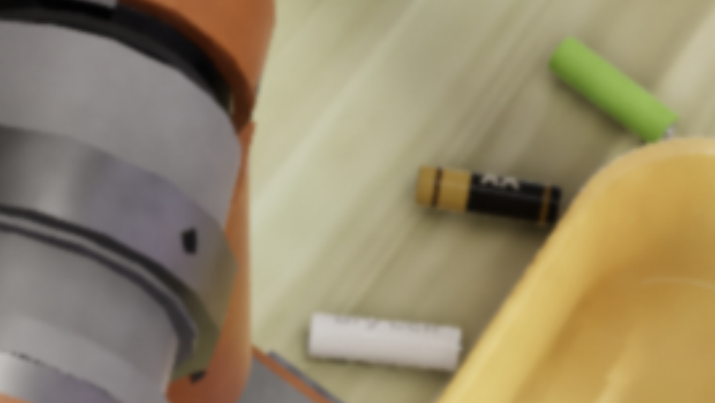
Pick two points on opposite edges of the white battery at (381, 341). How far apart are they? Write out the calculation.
Actual size ≈ 5.0 cm
Endpoints: (310, 334), (460, 349)
Size in the image = √((460 − 310)² + (349 − 334)²) = 151 px
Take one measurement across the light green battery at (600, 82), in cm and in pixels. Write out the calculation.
Actual size ≈ 5.1 cm
Endpoints: (556, 49), (671, 135)
Size in the image = √((671 − 556)² + (135 − 49)²) = 144 px
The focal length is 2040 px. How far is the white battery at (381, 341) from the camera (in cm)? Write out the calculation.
Distance from the camera = focal length × actual size ÷ size in the image = 2040 × 5.0 ÷ 151 = 67.5 cm
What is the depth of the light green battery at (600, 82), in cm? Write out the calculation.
Distance from the camera = focal length × actual size ÷ size in the image = 2040 × 5.1 ÷ 144 = 72.2 cm
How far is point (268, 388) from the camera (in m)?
0.405
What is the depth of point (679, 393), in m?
0.683
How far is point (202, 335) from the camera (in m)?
0.267
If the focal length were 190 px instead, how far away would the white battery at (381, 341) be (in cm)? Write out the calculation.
Distance from the camera = focal length × actual size ÷ size in the image = 190 × 5.0 ÷ 151 = 6.3 cm
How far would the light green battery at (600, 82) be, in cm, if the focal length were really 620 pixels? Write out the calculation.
Distance from the camera = focal length × actual size ÷ size in the image = 620 × 5.1 ÷ 144 = 22.0 cm
